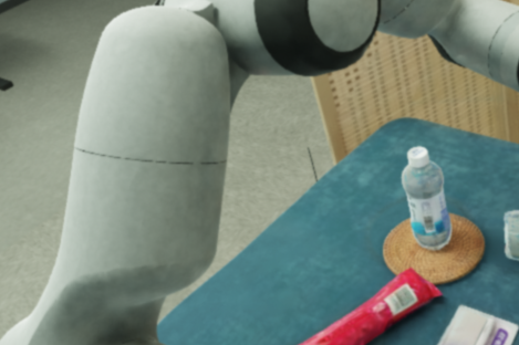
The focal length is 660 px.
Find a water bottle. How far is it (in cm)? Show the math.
Position in the image: (419, 194)
Edges: (409, 209), (445, 203)
Size in pixels = sqrt((445 - 409)^2 + (209 - 203)^2) = 36 px
True size: about 5.5 cm
Depth = focal length * true size / size in pixels = 660 * 5.5 / 36 = 100.8 cm
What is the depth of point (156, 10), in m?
0.463
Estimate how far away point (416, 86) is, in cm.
150.4
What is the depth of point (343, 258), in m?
1.067
